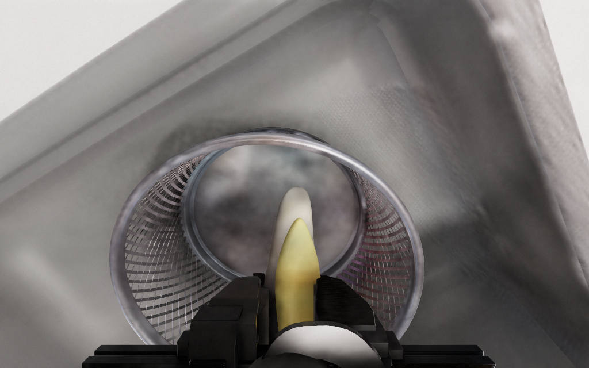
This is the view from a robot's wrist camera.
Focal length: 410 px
<question>With respect to the gripper, is the grey mesh basket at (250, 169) located on the left or on the right? Format: JSON</question>
<answer>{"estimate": "left"}</answer>
<question>Depth to the grey mesh basket, please. In meters, please. Format: JSON</question>
<answer>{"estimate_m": 0.178}</answer>
<question>What is the up/down distance the TCP must travel in the tool frame to align with the grey mesh basket in meters? Format: JSON Positive means up.</question>
<answer>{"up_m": 0.049}</answer>
